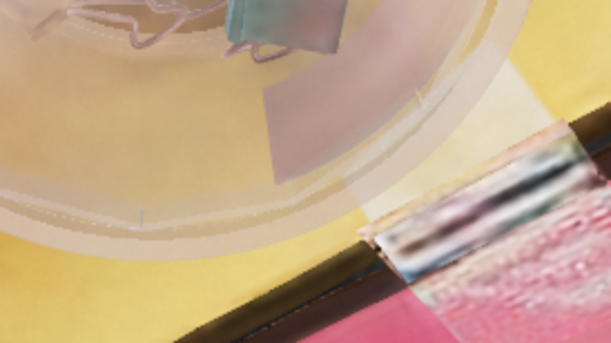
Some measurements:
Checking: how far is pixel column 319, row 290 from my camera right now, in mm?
237 millimetres.
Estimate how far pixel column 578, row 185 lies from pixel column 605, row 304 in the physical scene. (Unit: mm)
38 millimetres.
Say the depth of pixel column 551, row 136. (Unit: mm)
219 millimetres.
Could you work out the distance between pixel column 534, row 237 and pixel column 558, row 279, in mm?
15 millimetres.
